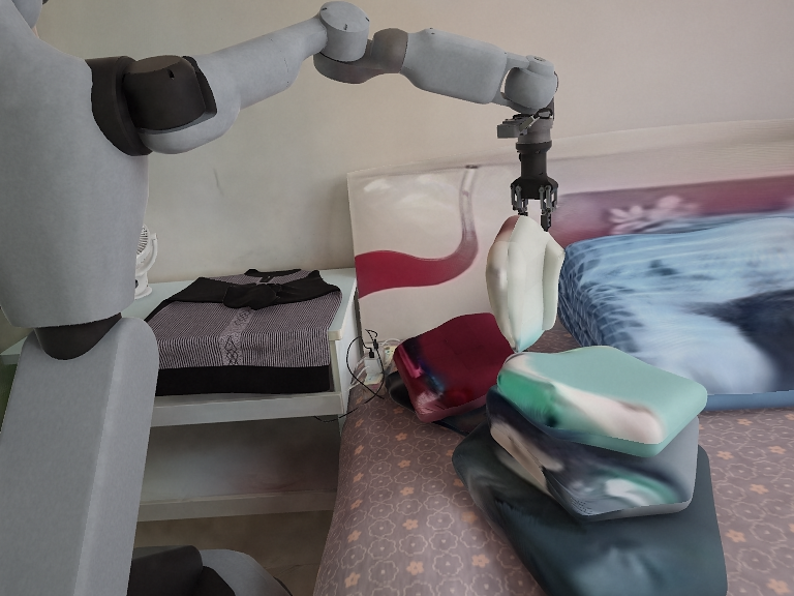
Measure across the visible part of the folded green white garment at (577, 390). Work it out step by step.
Physical size ~ 31.5 cm
Opposite edges: (498, 374), (695, 416)
Apparent size = sqrt((695 - 498)**2 + (416 - 374)**2) = 201 px
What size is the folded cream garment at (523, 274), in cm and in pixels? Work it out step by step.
Physical size ~ 27.3 cm
Opposite edges: (513, 350), (531, 218)
Apparent size = sqrt((531 - 513)**2 + (350 - 218)**2) = 133 px
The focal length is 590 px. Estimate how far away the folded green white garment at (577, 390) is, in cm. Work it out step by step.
Distance from the camera = focal length * physical size / apparent size = 590 * 31.5 / 201 = 92.5 cm
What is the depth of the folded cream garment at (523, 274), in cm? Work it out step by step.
Distance from the camera = focal length * physical size / apparent size = 590 * 27.3 / 133 = 121.1 cm
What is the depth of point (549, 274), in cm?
119.9
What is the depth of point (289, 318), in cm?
140.3
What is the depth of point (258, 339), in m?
1.32
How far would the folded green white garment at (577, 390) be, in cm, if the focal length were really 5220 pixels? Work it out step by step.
Distance from the camera = focal length * physical size / apparent size = 5220 * 31.5 / 201 = 818.1 cm
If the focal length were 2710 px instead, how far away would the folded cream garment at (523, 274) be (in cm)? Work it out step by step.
Distance from the camera = focal length * physical size / apparent size = 2710 * 27.3 / 133 = 556.3 cm
